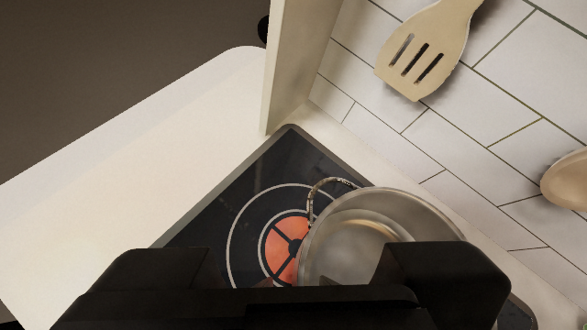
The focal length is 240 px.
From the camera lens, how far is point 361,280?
7.20 inches

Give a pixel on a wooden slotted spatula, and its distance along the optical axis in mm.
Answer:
(432,23), 124 mm

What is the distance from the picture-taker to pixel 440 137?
0.189 meters

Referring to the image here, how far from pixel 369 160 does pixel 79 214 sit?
0.797ft

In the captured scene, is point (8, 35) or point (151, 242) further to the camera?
point (8, 35)

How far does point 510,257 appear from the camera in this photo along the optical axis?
0.221 meters

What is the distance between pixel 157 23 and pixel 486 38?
1.233 meters

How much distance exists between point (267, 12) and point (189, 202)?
1.256 m

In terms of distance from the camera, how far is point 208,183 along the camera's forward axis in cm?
19.8

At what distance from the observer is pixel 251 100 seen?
0.794 feet

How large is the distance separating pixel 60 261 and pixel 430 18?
26.8 centimetres

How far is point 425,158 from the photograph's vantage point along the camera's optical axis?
211 millimetres

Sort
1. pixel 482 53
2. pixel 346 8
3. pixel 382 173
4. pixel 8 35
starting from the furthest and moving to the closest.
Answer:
pixel 8 35, pixel 382 173, pixel 346 8, pixel 482 53

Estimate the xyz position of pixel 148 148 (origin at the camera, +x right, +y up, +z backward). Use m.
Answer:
(-0.123, 0.014, -0.201)

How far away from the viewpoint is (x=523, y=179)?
0.169m

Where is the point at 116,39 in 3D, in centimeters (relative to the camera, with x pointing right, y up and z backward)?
(-69.7, 49.2, -93.2)

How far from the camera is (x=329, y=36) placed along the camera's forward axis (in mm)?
190

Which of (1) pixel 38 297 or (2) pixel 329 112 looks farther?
(2) pixel 329 112
